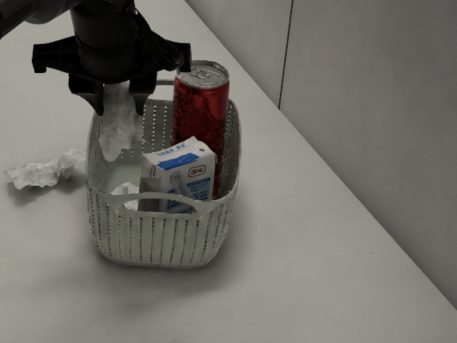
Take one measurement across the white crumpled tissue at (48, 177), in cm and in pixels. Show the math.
Physical size ≈ 2.6 cm
Opposite edges: (44, 164), (51, 186)
Size in pixels = √((51 - 44)² + (186 - 164)²) = 23 px
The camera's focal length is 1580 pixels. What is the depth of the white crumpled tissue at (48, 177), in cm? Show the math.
Depth = focal length · physical size / size in pixels = 1580 · 2.6 / 23 = 178.6 cm
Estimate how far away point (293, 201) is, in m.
1.693
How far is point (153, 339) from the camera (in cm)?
149.3
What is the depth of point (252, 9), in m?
1.868
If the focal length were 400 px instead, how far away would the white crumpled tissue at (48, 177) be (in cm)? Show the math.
Depth = focal length · physical size / size in pixels = 400 · 2.6 / 23 = 45.2 cm
